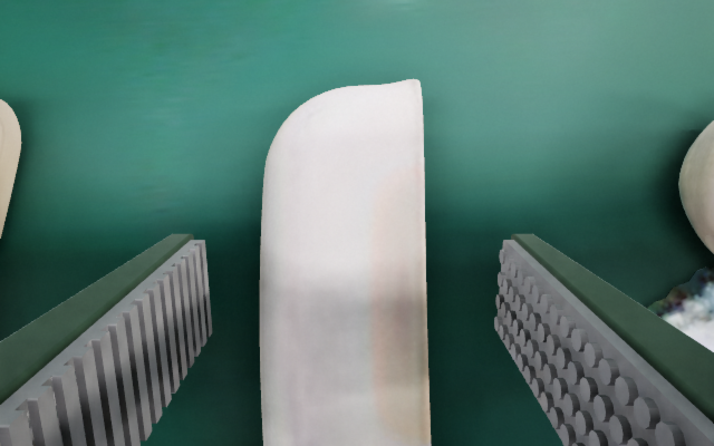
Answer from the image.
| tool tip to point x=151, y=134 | 3 inches |
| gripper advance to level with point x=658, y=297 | 1 inch |
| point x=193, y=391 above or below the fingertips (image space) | below |
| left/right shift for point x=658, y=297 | right 3 inches |
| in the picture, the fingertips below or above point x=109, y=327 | above |
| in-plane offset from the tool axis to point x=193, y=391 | left 2 inches; down 2 inches |
